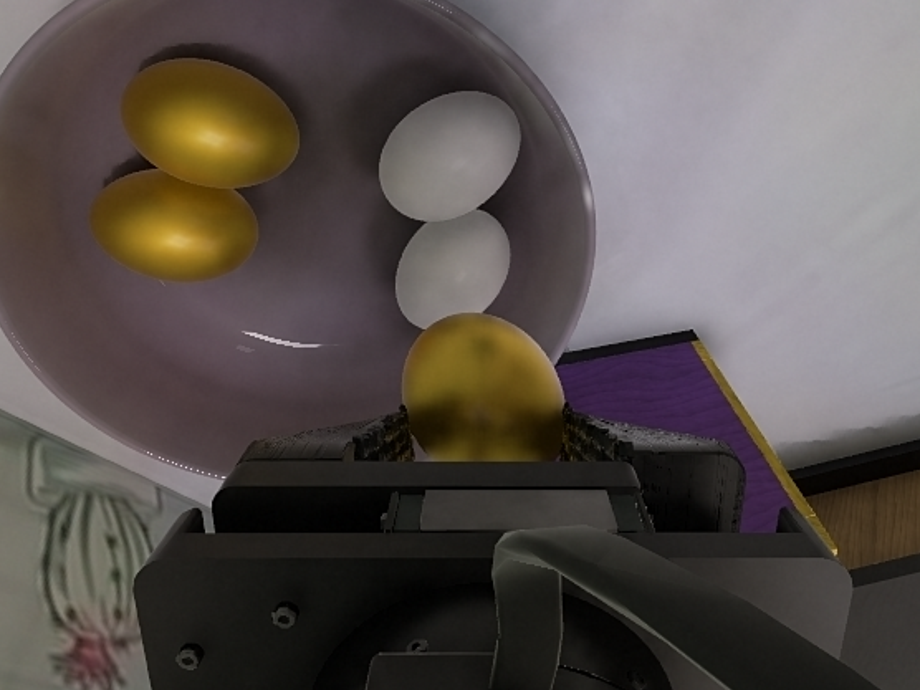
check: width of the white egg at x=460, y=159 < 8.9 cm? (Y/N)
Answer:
Y
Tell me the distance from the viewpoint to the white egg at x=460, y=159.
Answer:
24.9 cm
